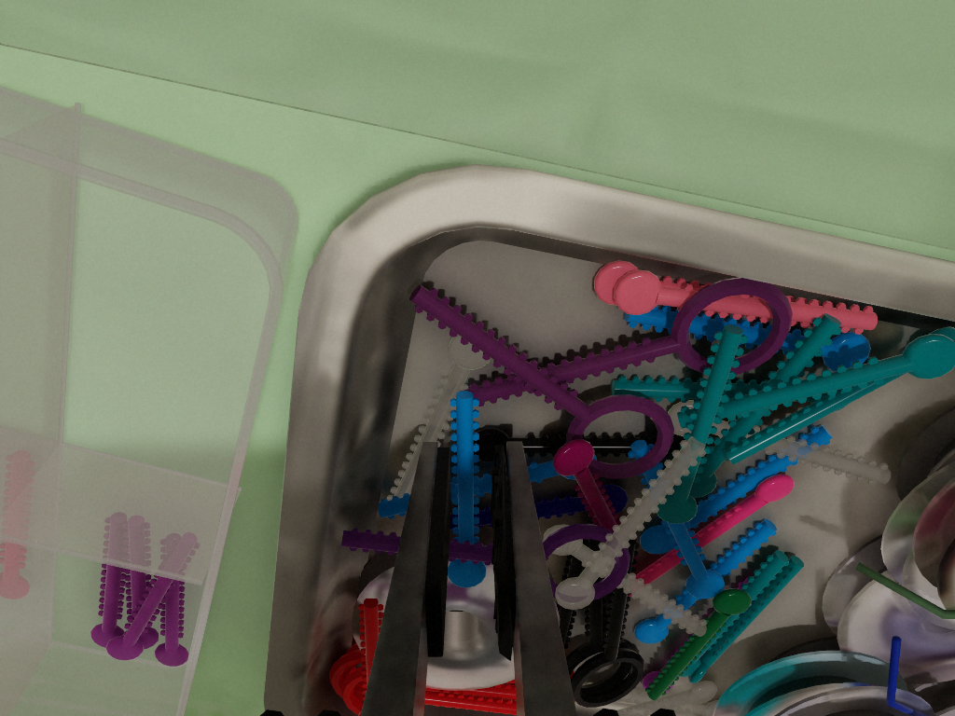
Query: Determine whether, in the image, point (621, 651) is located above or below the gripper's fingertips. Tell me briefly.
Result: In the image, point (621, 651) is below the gripper's fingertips.
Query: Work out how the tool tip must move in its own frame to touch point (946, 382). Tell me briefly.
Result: Move 121 mm right, 21 mm up and 12 mm forward.
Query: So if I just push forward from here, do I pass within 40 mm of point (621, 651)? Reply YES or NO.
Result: NO
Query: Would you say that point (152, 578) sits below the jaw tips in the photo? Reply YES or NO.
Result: YES.
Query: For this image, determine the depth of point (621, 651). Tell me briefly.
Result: The distance between the lens and point (621, 651) is 223 mm.
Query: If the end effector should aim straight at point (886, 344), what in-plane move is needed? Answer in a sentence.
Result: To aim the arm at point (886, 344), jog it 102 mm right and 32 mm up.
